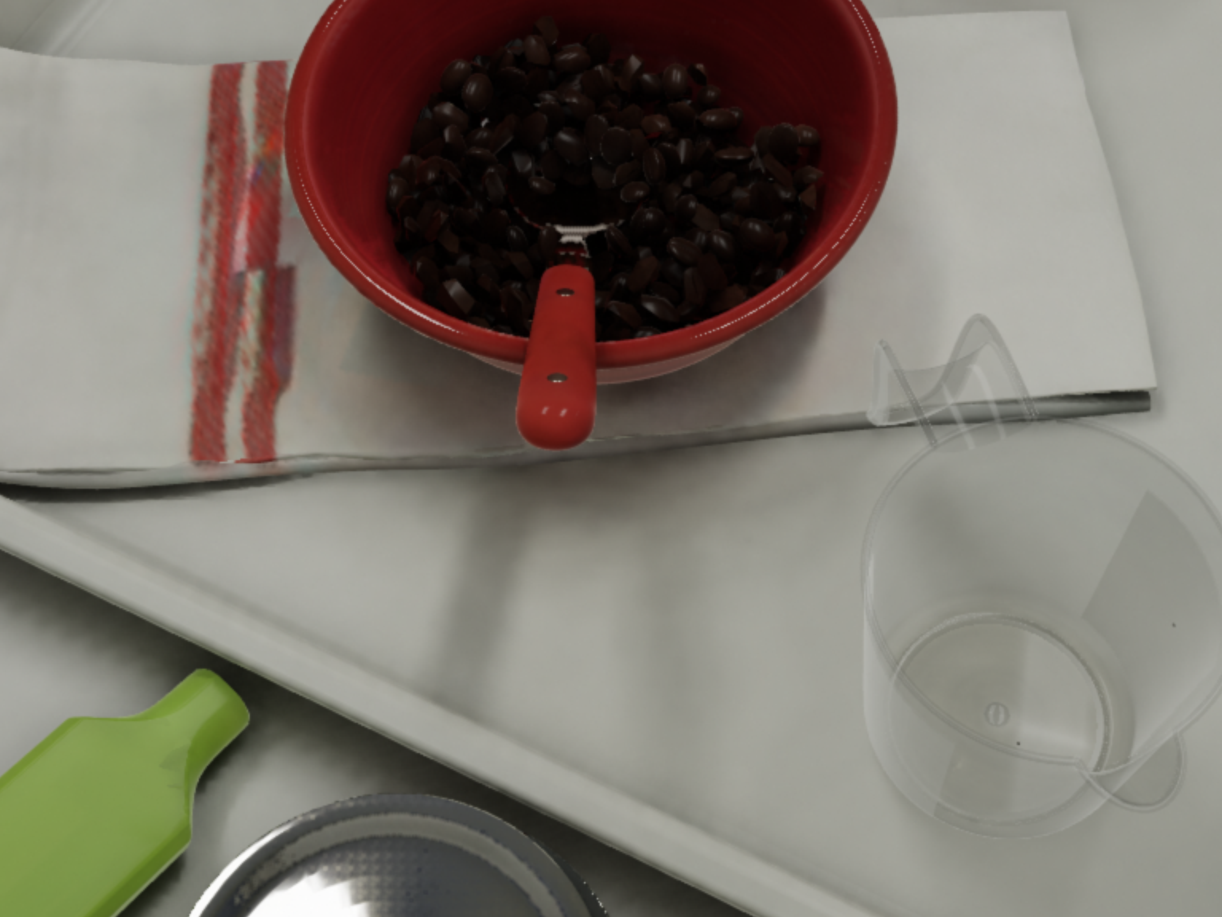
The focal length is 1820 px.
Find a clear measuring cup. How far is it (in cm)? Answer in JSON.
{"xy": [987, 556], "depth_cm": 46.0}
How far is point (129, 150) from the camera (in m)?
0.544
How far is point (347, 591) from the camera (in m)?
0.485
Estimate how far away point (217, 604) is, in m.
0.457
